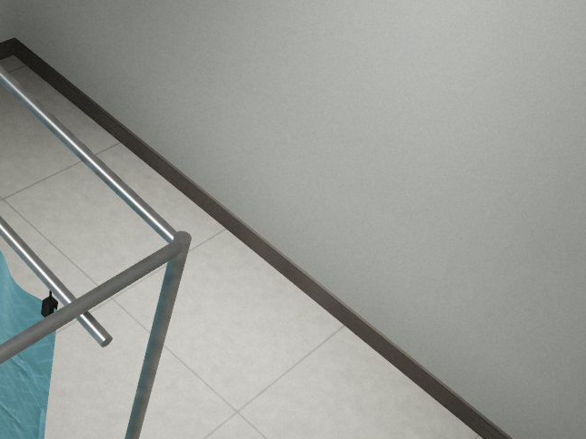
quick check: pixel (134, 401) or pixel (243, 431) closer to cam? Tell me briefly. Pixel (134, 401) is closest.
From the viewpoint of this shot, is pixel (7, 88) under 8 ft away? yes
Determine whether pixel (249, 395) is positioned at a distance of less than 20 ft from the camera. yes
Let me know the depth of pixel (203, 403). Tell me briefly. It's 9.8 ft away.
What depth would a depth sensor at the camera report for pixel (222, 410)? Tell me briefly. Depth: 9.8 ft.
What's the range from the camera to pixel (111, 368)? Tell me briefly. Somewhere near 9.8 ft.
